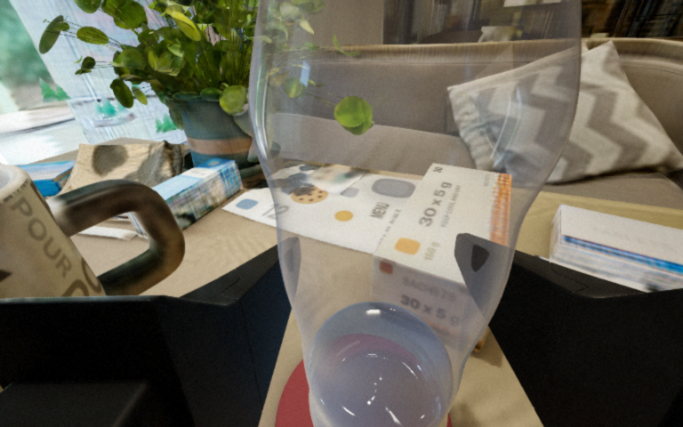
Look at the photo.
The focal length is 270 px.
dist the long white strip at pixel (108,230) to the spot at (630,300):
383 mm.
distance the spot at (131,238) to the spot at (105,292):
173 mm.
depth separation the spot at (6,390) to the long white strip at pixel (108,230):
247 mm.
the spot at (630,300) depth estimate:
48 mm.
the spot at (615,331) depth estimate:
51 mm.
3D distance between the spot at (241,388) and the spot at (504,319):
75 mm.
